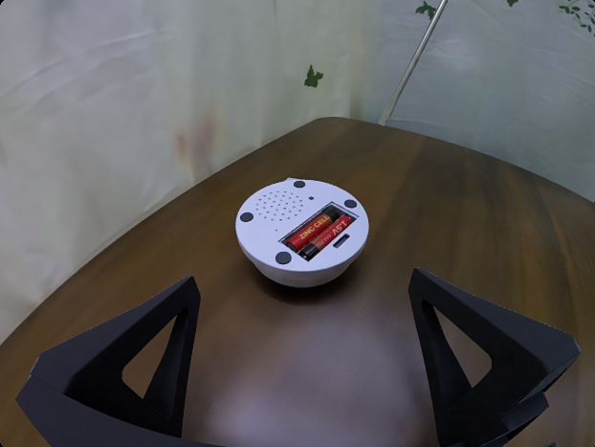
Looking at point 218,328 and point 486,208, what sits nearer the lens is point 218,328.
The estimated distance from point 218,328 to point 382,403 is 10.9 centimetres.
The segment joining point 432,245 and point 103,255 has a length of 31.3 centimetres.
